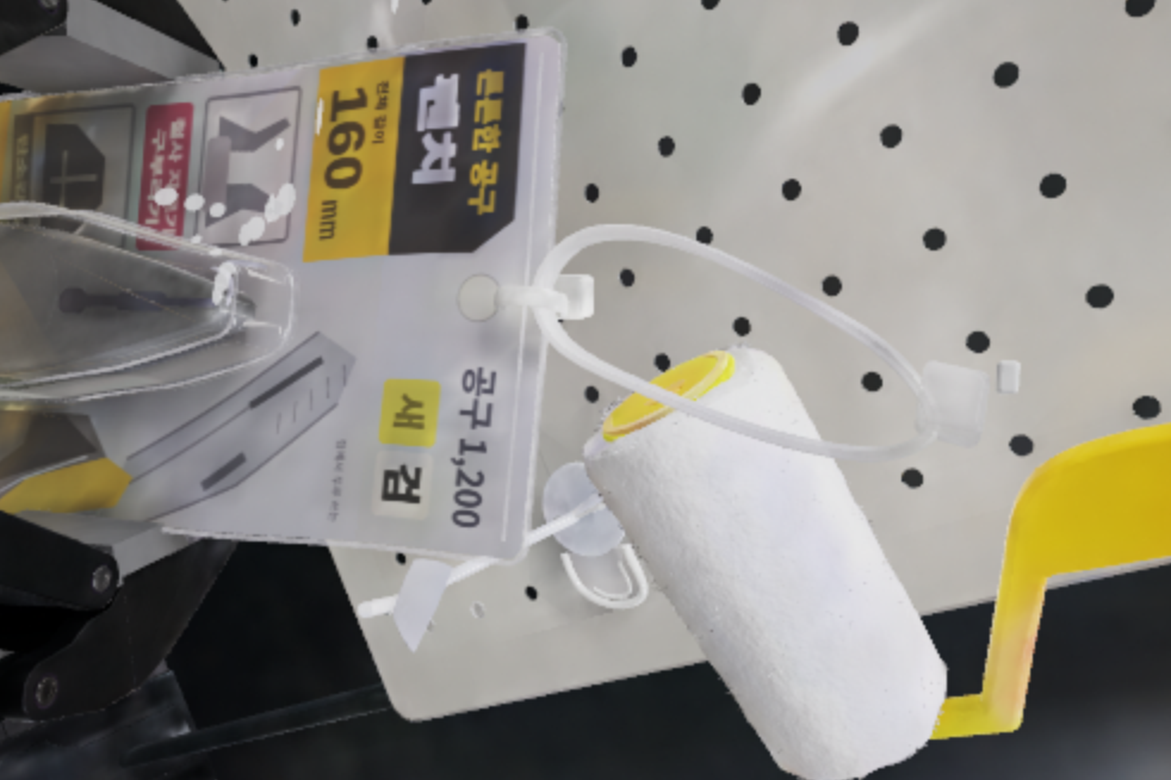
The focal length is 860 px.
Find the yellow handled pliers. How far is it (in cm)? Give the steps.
Pixel: (127, 308)
Opposite edges: (395, 45), (460, 559)
Size in pixels = sqrt((460 - 395)^2 + (559 - 45)^2) = 518 px
Actual size ≈ 7.0 cm
Distance = focal length * actual size / size in pixels = 860 * 7.0 / 518 = 11.6 cm
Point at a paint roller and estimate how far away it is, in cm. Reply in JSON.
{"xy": [809, 688], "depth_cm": 15.5}
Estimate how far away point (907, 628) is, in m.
0.161
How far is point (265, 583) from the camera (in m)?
0.498
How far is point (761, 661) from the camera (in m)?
0.155
